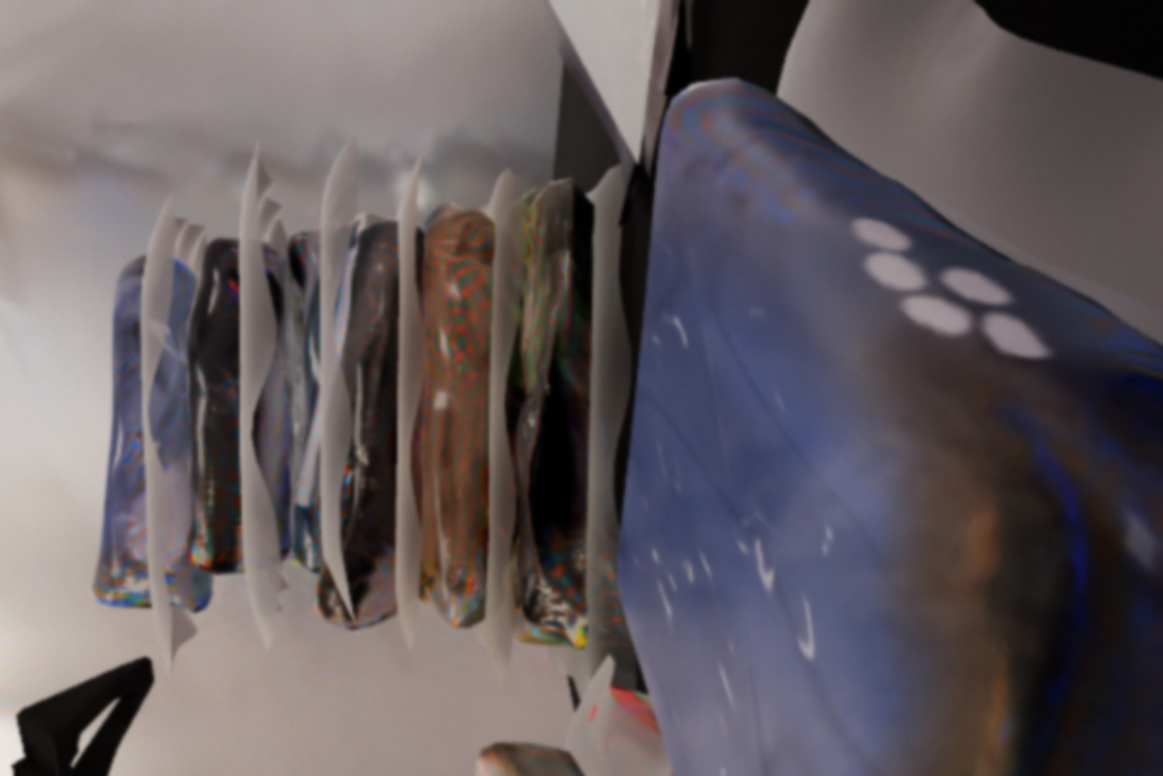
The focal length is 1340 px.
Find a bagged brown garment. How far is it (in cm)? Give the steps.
Position in the image: (468, 404)
Endpoints: (471, 627), (473, 208)
Apparent size = sqrt((473 - 471)**2 + (627 - 208)**2) = 419 px
Actual size ~ 17.3 cm
Distance = focal length * actual size / apparent size = 1340 * 17.3 / 419 = 55.3 cm
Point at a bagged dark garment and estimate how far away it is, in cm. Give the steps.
Position in the image: (260, 445)
Endpoints: (187, 395), (293, 396)
Apparent size = sqrt((293 - 187)**2 + (396 - 395)**2) = 106 px
Actual size ~ 4.8 cm
Distance = focal length * actual size / apparent size = 1340 * 4.8 / 106 = 60.7 cm
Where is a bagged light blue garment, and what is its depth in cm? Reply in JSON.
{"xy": [312, 482], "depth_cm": 59.8}
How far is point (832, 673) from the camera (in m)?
0.213
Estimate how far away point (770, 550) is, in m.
0.246
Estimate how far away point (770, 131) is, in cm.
27.6
